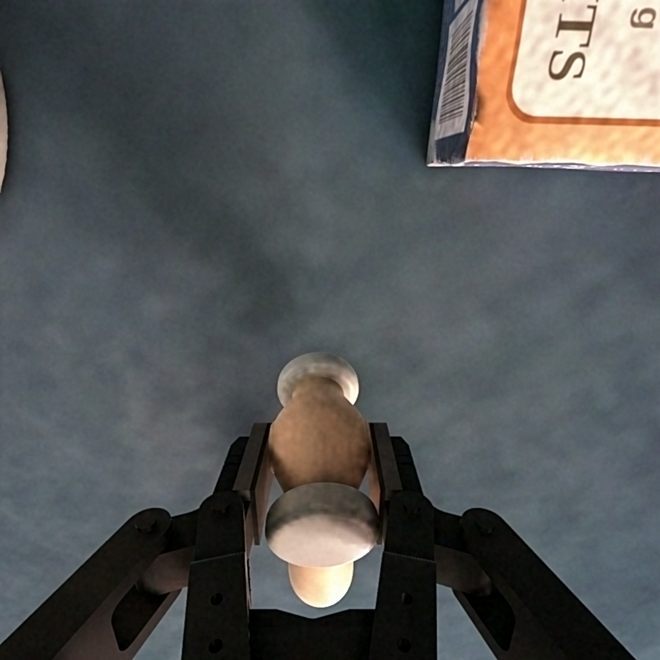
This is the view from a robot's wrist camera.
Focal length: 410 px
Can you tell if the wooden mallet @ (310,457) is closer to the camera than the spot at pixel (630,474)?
Yep

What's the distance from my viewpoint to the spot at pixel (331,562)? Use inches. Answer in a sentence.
The distance between the lens and the spot at pixel (331,562) is 4.9 in.

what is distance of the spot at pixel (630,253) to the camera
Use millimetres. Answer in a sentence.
From the viewpoint of this photo, the spot at pixel (630,253) is 183 mm away.

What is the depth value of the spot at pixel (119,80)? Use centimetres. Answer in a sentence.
Seen from the camera, the spot at pixel (119,80) lies at a depth of 15.7 cm.

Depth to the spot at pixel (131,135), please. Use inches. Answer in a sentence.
The camera is separated from the spot at pixel (131,135) by 6.5 in.

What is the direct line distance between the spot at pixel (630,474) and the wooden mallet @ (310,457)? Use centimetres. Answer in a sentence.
distance from the spot at pixel (630,474) to the wooden mallet @ (310,457) is roughly 20.4 cm

